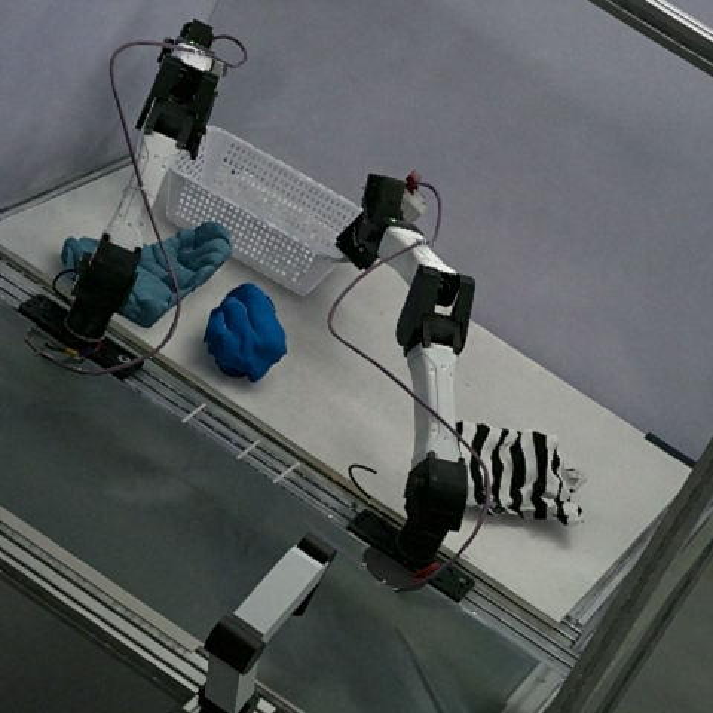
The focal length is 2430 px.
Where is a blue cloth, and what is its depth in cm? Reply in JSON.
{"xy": [236, 342], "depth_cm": 373.2}
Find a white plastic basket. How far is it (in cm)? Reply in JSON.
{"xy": [198, 204], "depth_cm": 422.0}
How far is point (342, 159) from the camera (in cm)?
438.6
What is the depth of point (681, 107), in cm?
411.7
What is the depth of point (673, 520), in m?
3.117
